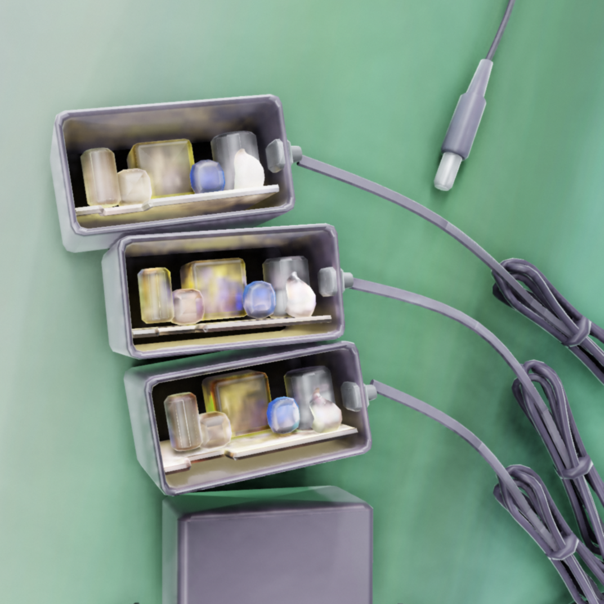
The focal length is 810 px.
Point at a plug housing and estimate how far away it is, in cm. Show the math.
Location: (272, 585)
Edge pixels: (162, 590), (372, 579)
Size in pixels = √((372 - 162)² + (590 - 579)²) = 210 px
Real size ≈ 5.2 cm
Distance from the camera = focal length · real size / size in pixels = 810 · 5.2 / 210 = 20.1 cm
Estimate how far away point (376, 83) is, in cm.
22.7
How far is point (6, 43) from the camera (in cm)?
20.1
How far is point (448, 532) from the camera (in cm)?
23.5
